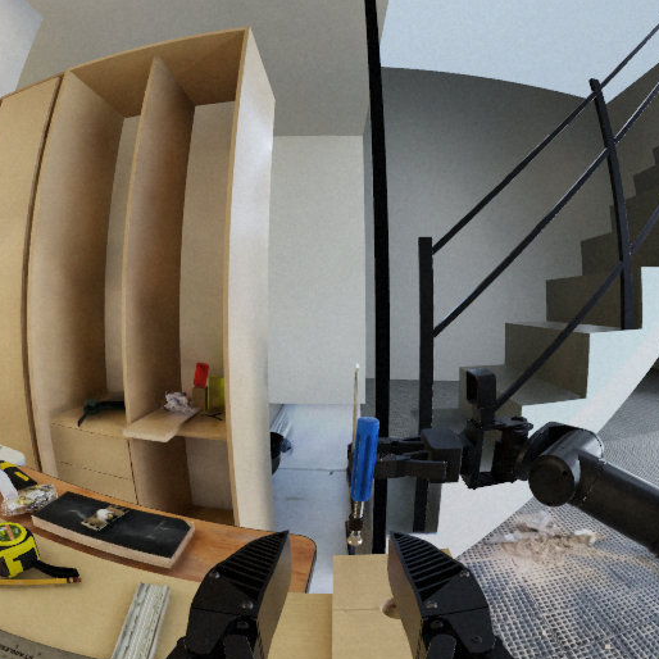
Camera-to-yellow tape measure at (22, 551) range? I need it in inches. Round it. Write numbers in words. Eleven inches.
Compare the depth of the spot at pixel (153, 154) and the black board at (140, 528); which is closer to the camera? The black board at (140, 528).
The clamp at (363, 486) is how far from the camera? I need it in inches. Round it. Write numbers in words. Sixteen inches.
Camera distance of the spot at pixel (55, 245)? I need it in inches. Round it. Write numbers in words. Forty-nine inches.
Distance from the clamp at (363, 486) to the black board at (140, 528)? I need it in inches. Round it. Write numbers in words. Thirteen inches.
Which is nearest the camera out of the spot at pixel (51, 223) and the spot at pixel (71, 582)? The spot at pixel (71, 582).
camera to the spot at pixel (96, 587) distance pls
I need it in inches. Round it. Write numbers in words. Twelve inches.
What's the camera's distance to the spot at pixel (103, 103)? I need it in inches. Round it. Write numbers in words. Fifty-four inches.
